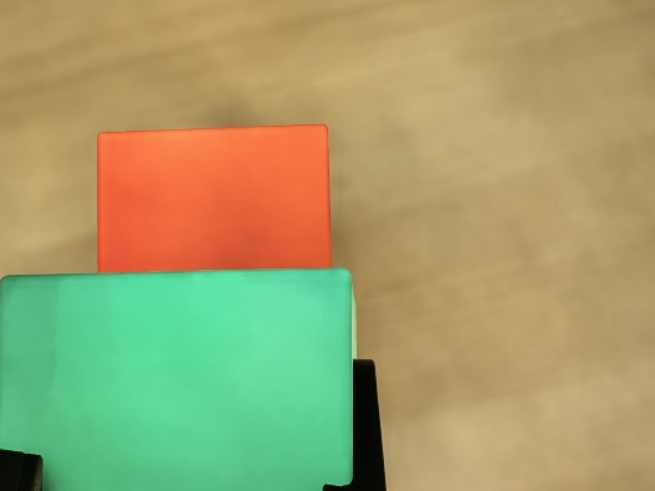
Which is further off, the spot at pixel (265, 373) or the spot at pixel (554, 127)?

spot at pixel (554, 127)

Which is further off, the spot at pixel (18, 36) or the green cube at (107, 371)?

spot at pixel (18, 36)

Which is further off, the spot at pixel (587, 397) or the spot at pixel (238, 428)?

spot at pixel (587, 397)

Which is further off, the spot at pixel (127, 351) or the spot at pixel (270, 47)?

spot at pixel (270, 47)

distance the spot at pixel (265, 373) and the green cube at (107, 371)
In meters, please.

0.016

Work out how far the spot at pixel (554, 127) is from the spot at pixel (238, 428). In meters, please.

0.142

